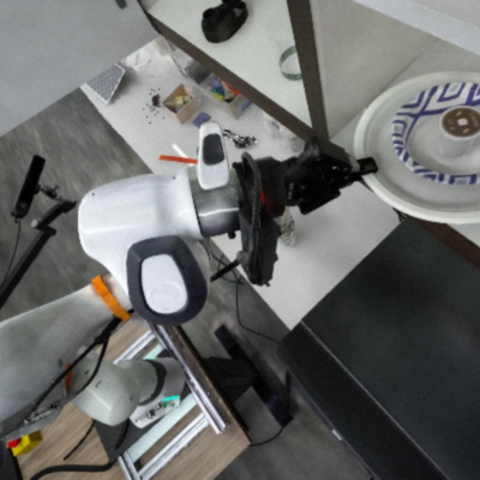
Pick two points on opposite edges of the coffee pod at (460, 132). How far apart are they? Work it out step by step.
Real span: about 4.8 cm
Edge pixels: (440, 115), (472, 143)
Span in pixels = sqrt((472 - 440)^2 + (143 - 115)^2) = 43 px
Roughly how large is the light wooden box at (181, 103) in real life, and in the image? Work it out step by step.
Real span: about 15.4 cm
Edge pixels: (170, 92), (193, 115)
Span in pixels = sqrt((193 - 170)^2 + (115 - 92)^2) = 33 px
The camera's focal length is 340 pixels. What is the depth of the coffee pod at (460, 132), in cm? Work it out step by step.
Depth = focal length * real span / span in pixels = 340 * 4.8 / 43 = 38.0 cm
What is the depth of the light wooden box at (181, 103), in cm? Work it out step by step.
Depth = focal length * real span / span in pixels = 340 * 15.4 / 33 = 158.7 cm
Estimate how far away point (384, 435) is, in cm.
55.2
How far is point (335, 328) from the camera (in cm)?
62.8
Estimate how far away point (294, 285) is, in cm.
114.1
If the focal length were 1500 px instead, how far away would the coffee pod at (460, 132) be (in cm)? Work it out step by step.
Depth = focal length * real span / span in pixels = 1500 * 4.8 / 43 = 167.4 cm
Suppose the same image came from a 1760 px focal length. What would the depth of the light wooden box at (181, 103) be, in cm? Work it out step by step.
Depth = focal length * real span / span in pixels = 1760 * 15.4 / 33 = 821.3 cm
